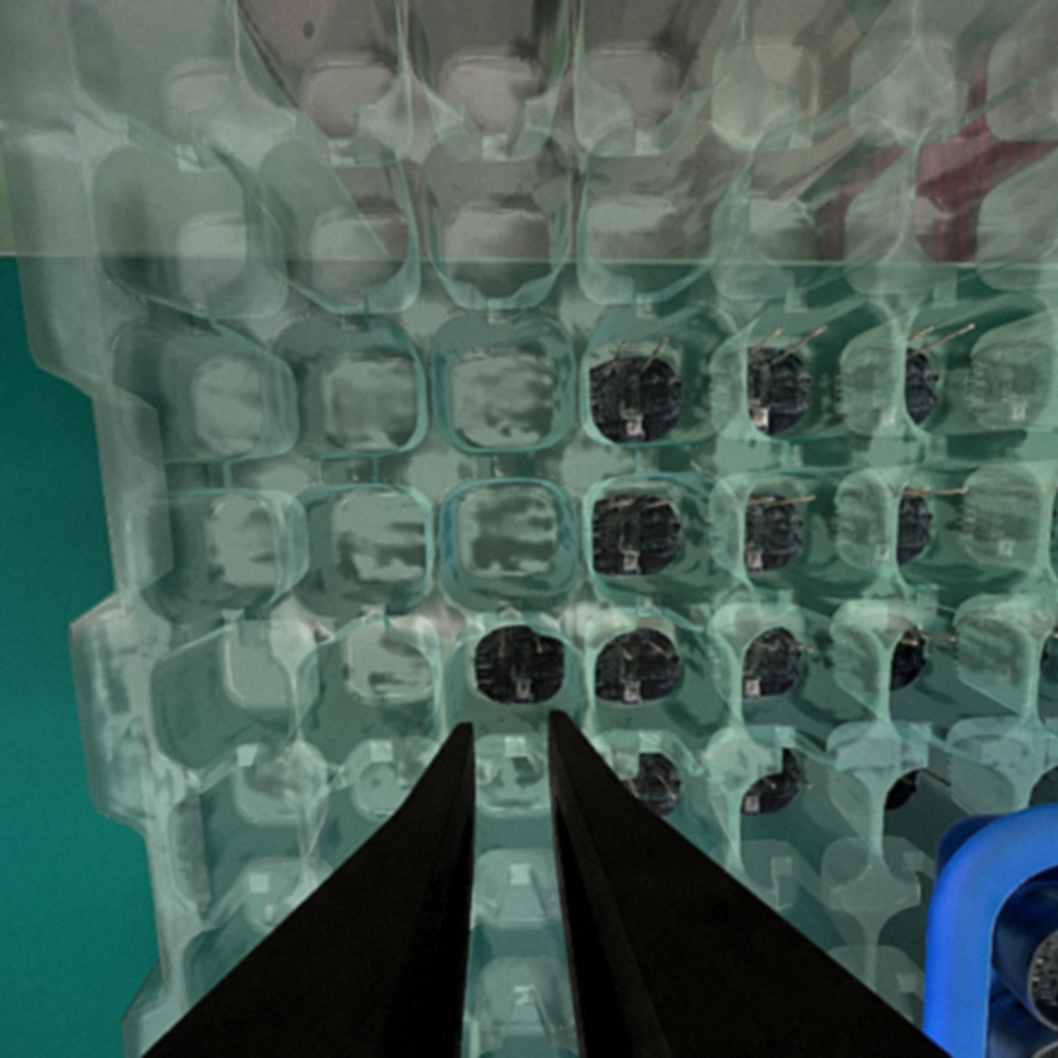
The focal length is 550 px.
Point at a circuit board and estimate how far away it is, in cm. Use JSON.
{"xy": [640, 550], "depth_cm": 13.5}
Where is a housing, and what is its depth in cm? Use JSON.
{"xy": [1022, 924], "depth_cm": 11.1}
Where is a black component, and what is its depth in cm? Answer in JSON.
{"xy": [779, 377], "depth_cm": 13.1}
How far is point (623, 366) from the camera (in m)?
0.13
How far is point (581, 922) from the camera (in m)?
0.08
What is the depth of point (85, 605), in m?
0.14
